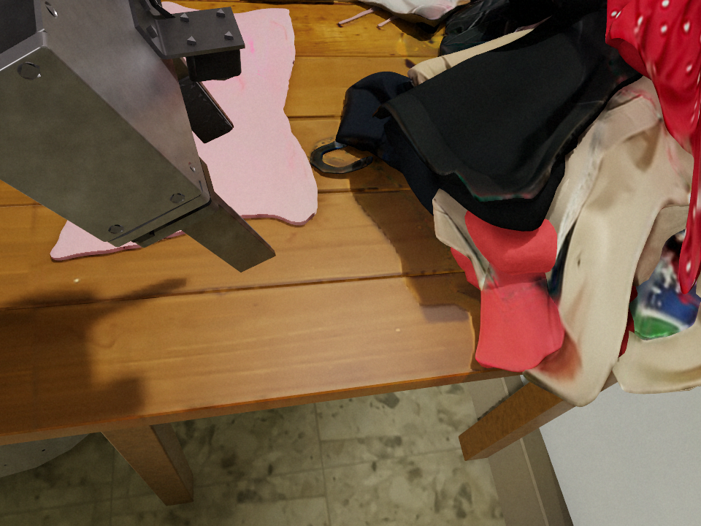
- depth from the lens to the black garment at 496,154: 44cm
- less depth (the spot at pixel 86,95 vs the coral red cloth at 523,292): The spot at pixel 86,95
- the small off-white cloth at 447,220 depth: 46cm
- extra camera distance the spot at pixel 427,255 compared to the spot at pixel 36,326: 9cm
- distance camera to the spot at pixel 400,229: 51cm
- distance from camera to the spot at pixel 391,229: 51cm
